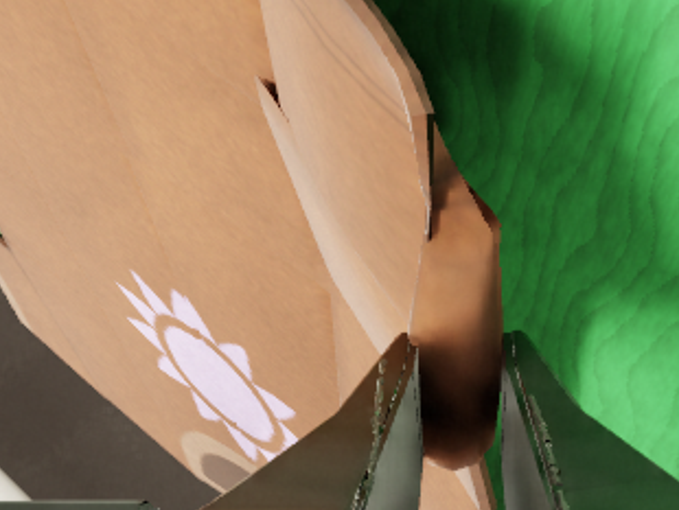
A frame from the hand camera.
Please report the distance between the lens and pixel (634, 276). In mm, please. 193 mm
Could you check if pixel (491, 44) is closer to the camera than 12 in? Yes
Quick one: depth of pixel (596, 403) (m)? 0.233 m
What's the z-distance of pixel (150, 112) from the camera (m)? 0.296 m
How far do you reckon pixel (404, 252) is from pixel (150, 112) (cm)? 14.1 cm
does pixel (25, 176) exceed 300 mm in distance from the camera Yes
